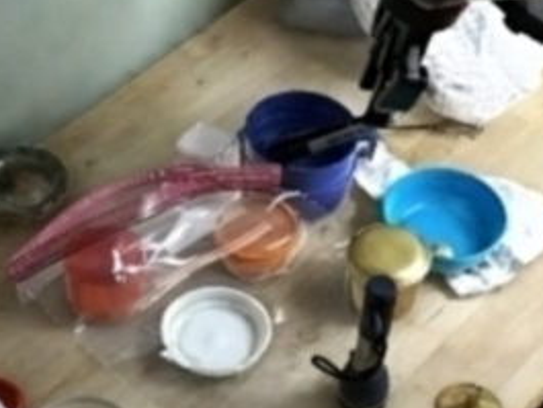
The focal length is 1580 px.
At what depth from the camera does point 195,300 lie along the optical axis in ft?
4.642

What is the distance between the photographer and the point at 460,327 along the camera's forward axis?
4.676 ft

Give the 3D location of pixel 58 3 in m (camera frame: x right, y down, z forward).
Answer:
(-0.200, -0.188, 1.474)

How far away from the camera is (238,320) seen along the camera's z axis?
141.0cm

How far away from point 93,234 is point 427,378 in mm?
316

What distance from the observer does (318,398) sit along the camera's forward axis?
1362 mm

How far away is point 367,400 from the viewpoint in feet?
4.366

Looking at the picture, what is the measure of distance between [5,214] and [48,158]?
0.259ft

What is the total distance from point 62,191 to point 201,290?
0.173 meters

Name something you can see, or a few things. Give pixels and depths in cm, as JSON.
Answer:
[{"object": "clear zip bag", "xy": [187, 247], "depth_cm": 141.6}]

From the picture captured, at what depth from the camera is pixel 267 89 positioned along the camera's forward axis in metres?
1.624

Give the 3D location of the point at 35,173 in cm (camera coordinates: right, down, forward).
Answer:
(-22.5, -2.9, 150.6)

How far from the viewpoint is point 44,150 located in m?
1.512

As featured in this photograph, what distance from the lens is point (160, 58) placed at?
164.7cm
